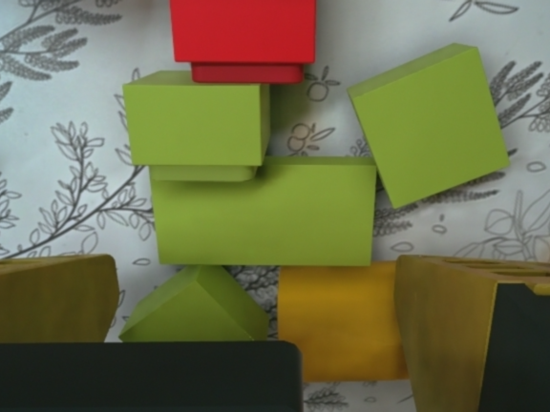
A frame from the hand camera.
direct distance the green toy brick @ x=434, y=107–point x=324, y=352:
7.3 centimeters
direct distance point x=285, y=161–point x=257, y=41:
4.0 centimeters
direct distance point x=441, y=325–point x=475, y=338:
1.6 centimeters
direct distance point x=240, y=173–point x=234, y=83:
2.2 centimeters
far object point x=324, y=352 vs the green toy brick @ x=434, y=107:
point x=324, y=352
